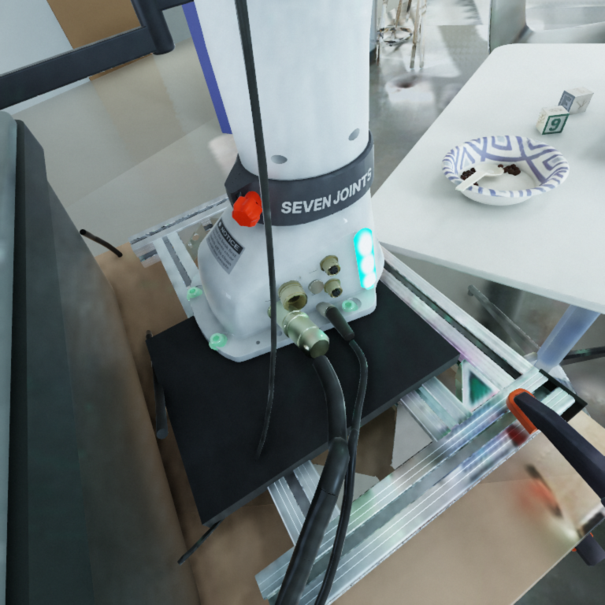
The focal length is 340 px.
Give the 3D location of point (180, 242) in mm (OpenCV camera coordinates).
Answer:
(-174, -86, 490)

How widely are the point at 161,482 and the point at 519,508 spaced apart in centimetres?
29.1

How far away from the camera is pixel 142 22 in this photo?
478mm

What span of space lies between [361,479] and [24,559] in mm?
215

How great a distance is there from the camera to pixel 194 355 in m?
0.341

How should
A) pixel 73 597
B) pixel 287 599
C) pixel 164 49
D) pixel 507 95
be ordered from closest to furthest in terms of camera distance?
pixel 73 597
pixel 287 599
pixel 164 49
pixel 507 95

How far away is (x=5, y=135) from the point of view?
1.025 ft

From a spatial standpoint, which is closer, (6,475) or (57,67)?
(6,475)

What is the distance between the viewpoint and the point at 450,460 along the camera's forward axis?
0.882 feet

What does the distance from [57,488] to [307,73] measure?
0.236 m

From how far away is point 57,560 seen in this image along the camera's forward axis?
108 mm

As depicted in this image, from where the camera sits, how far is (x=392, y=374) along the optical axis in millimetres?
295

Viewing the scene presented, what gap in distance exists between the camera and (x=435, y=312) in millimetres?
345

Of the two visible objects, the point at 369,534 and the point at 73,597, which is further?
the point at 369,534

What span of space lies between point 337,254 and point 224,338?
0.455 feet

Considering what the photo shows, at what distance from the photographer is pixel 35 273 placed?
0.200 metres

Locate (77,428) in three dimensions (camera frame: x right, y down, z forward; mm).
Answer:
(-122, 68, 186)
